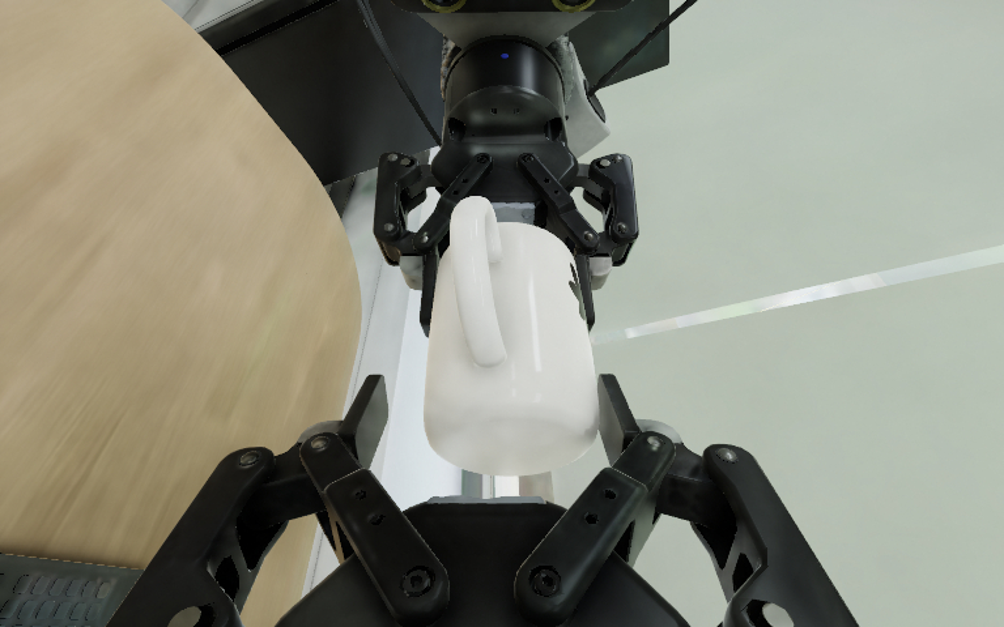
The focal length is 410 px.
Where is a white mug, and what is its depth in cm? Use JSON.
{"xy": [534, 357], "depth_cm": 14.0}
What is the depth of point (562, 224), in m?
0.210
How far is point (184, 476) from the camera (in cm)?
33.0
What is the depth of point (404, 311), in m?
0.883
